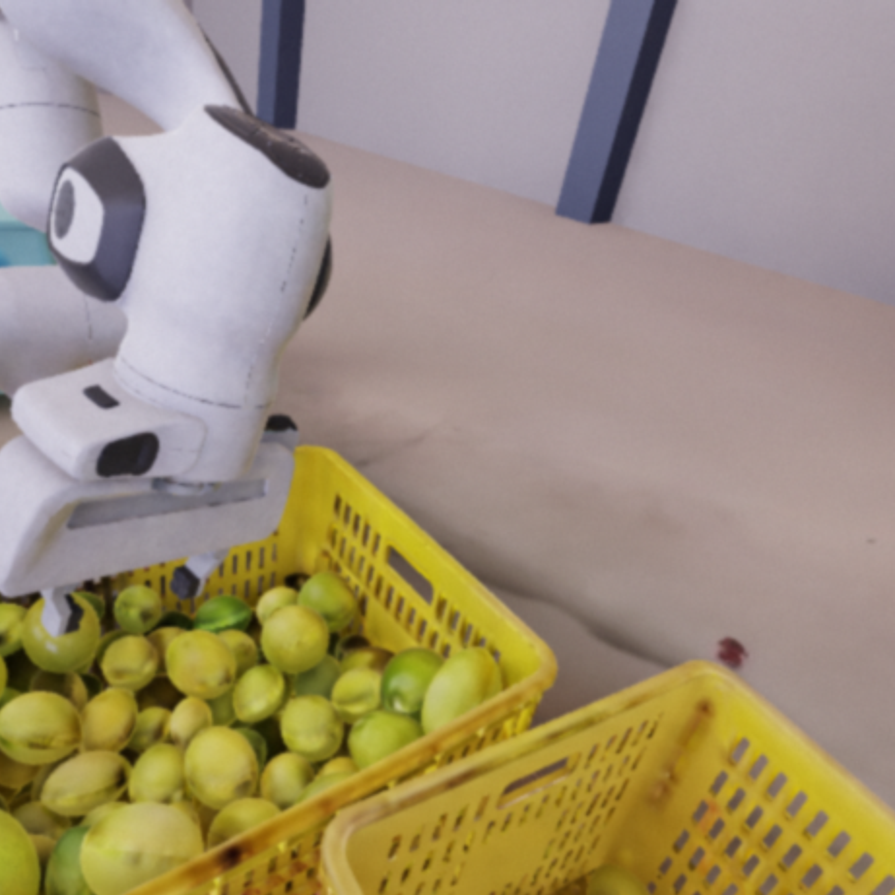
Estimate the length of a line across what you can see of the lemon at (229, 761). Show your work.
True size ≈ 5.1 cm
Opposite edges: (186, 780), (254, 751)
Size in the image = √((254 − 186)² + (780 − 751)²) = 74 px
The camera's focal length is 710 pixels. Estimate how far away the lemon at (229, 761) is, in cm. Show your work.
Depth = focal length × true size ÷ size in the image = 710 × 5.1 ÷ 74 = 48.9 cm
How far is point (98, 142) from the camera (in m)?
0.39
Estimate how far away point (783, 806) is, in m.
0.50
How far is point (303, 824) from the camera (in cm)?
39.1
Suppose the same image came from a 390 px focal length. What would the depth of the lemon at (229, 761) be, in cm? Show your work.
Depth = focal length × true size ÷ size in the image = 390 × 5.1 ÷ 74 = 26.9 cm
